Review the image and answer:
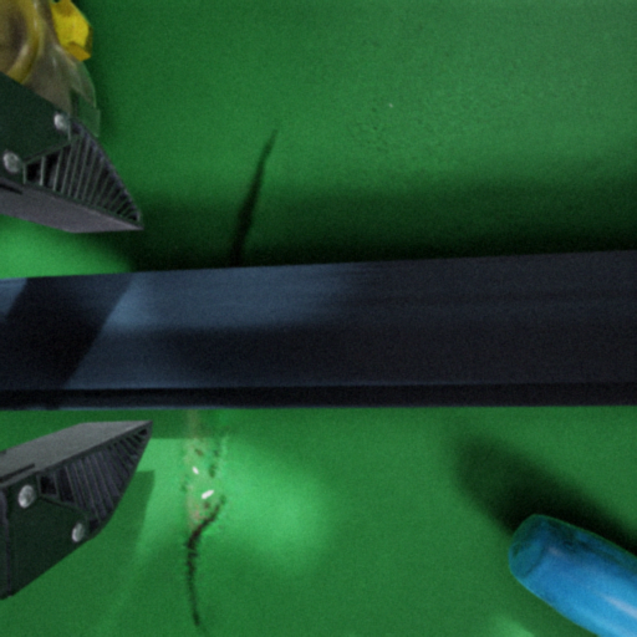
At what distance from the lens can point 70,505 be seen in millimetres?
135

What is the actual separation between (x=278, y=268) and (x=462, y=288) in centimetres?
6.4

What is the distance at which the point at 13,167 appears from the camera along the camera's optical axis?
0.118 m

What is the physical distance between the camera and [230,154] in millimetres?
219

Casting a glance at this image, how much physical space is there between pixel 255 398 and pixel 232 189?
0.087 metres

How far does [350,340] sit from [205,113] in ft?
0.378

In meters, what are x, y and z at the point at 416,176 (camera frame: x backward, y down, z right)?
(-0.209, -0.056, 0.039)

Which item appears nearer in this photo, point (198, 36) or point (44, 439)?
point (44, 439)

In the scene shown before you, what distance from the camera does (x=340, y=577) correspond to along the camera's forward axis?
21.5 cm

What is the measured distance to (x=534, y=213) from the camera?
0.203 metres

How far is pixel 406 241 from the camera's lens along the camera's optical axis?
21.0 centimetres

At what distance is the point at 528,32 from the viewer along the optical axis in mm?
202

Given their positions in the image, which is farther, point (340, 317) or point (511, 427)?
point (511, 427)

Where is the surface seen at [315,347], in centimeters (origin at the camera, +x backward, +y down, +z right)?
(-18.6, 1.0, -0.1)

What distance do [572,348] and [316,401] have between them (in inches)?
3.50

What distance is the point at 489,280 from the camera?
0.178 metres

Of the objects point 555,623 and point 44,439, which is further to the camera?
point 555,623
